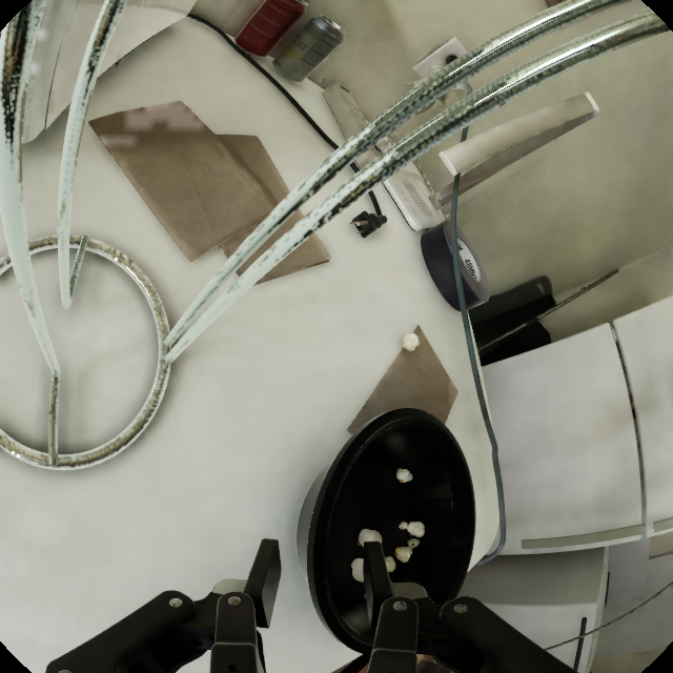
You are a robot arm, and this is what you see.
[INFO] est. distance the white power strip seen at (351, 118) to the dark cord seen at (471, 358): 41.0 cm
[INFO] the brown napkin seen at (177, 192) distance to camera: 19.5 cm
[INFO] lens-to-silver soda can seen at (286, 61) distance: 35.2 cm
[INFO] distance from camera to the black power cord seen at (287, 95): 35.5 cm
